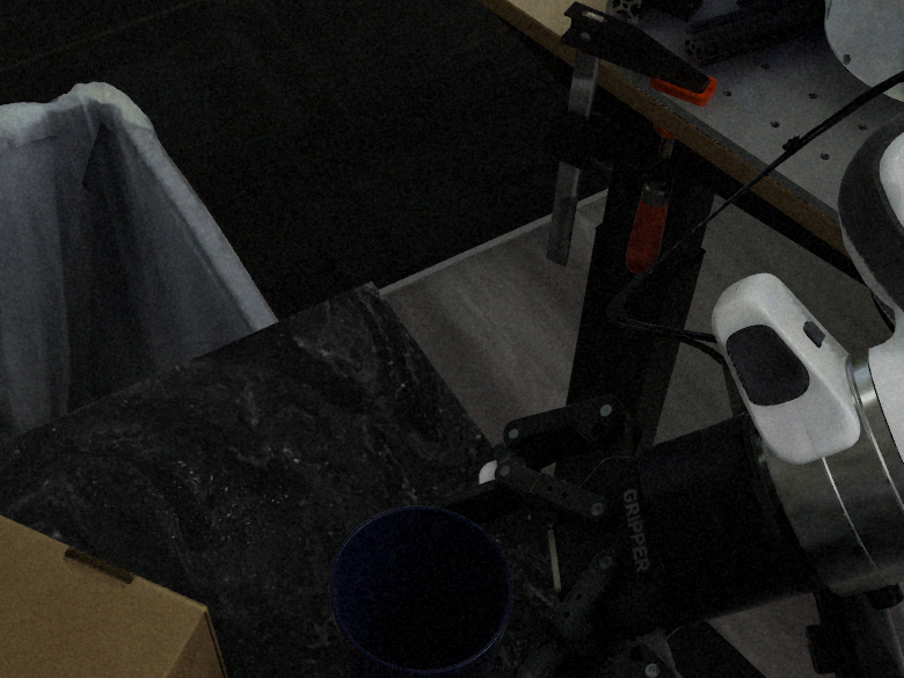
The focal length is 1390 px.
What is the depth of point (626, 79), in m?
0.972
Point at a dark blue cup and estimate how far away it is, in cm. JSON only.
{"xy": [421, 631], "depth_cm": 71.4}
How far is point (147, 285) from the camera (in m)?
1.324
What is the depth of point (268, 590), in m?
0.746
